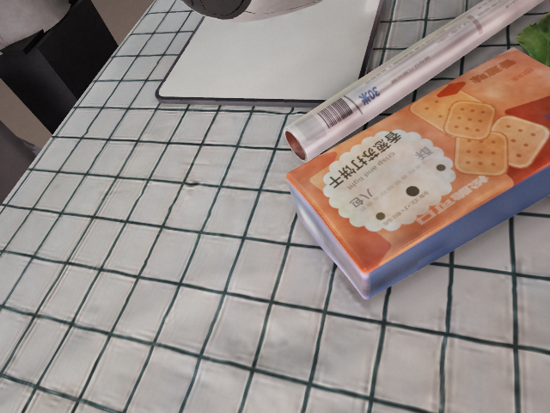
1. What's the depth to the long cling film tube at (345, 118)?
Somewhere near 350 mm.
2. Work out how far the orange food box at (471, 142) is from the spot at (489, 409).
Around 159 mm, point to point.
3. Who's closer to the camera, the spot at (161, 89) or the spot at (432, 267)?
The spot at (432, 267) sits closer.
